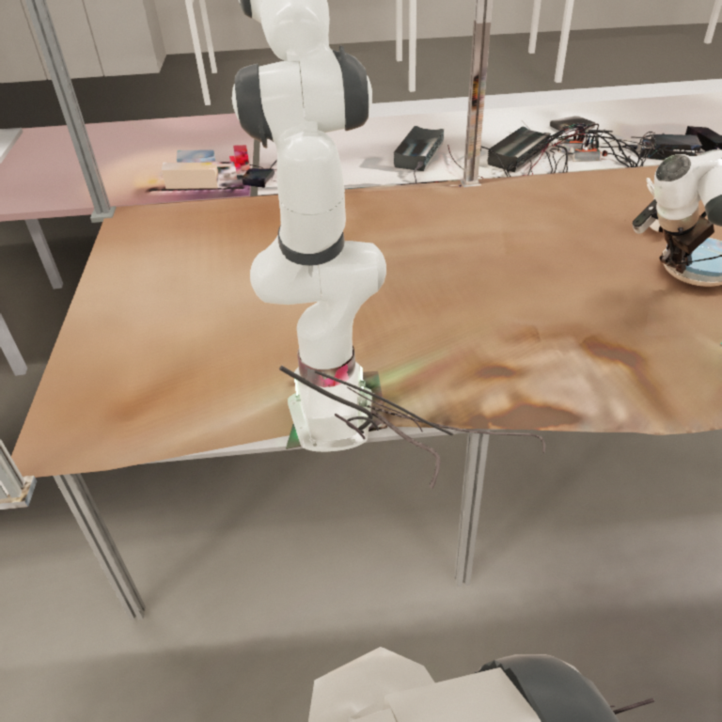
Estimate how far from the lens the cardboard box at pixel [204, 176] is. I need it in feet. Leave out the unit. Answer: 7.5
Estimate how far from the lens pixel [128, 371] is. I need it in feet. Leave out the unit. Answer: 5.3
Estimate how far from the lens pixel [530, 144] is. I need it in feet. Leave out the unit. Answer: 7.7
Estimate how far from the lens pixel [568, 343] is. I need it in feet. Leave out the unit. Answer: 5.3
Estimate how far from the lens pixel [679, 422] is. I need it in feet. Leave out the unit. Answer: 4.6
